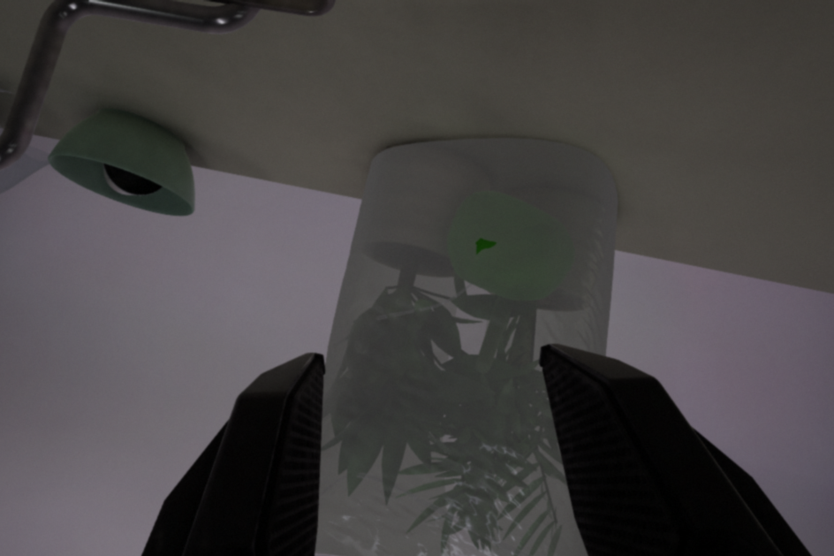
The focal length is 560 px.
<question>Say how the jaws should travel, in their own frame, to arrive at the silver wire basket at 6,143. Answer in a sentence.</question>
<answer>Measured from the fingertips in the gripper frame, the silver wire basket at 6,143 lies 0.073 metres left, 0.038 metres up and 0.008 metres forward.</answer>
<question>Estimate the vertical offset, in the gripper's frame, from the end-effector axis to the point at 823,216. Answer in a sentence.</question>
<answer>In the gripper's frame, the vertical correction needed to align with the point at 823,216 is 0.070 metres down.</answer>
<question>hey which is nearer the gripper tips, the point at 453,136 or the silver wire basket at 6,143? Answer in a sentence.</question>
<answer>I'd say the silver wire basket at 6,143.</answer>
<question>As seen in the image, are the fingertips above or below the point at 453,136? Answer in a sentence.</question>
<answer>In the image, the fingertips are below the point at 453,136.</answer>
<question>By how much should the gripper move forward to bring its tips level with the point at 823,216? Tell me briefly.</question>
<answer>Approx. 0.298 metres.</answer>
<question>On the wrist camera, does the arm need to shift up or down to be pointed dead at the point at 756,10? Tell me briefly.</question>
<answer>Looks like up.</answer>
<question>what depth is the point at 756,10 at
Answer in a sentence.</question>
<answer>The camera is 0.246 metres from the point at 756,10.</answer>
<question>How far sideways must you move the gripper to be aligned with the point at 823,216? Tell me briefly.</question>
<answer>Should be 0.312 metres right.</answer>
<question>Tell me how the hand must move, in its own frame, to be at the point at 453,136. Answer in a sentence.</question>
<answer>Using the gripper's own axes, the move from the fingertips to the point at 453,136 is 0.046 metres right, 0.022 metres down and 0.348 metres forward.</answer>
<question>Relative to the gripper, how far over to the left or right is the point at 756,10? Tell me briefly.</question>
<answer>Should be 0.156 metres right.</answer>
